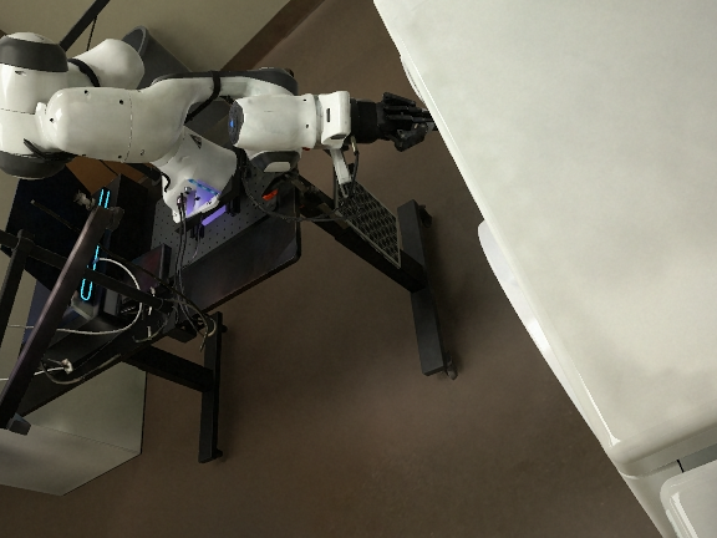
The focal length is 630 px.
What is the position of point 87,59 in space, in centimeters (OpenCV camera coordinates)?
(-51.1, -39.7, 115.4)

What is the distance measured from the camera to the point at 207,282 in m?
1.412

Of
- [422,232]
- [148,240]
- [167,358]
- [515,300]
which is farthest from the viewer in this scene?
[167,358]

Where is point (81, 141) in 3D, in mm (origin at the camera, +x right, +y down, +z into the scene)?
(-399, -184, 881)

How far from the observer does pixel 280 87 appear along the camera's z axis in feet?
3.478

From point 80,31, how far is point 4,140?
0.821 m

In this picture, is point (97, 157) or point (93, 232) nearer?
point (93, 232)

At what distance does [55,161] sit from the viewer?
0.928m

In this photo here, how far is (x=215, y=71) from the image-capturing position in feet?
3.328

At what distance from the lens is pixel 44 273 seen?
142.3 centimetres

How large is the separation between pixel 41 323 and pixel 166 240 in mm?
776

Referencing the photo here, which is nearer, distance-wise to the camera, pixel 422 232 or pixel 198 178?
pixel 198 178

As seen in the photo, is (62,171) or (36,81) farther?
(62,171)

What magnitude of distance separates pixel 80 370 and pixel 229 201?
649 millimetres

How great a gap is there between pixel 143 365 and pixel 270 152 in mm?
1355

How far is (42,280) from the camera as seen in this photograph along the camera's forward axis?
141.1 cm

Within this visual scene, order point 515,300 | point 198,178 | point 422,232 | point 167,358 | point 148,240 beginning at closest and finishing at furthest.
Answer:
point 515,300 → point 198,178 → point 148,240 → point 422,232 → point 167,358

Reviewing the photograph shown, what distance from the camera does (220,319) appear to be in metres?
2.496

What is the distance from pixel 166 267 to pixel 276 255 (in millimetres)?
377

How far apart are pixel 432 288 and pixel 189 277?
75.1 cm

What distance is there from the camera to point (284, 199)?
53.27 inches

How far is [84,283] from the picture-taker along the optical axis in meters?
1.509

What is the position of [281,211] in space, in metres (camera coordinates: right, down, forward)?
(-0.164, -0.124, 1.341)
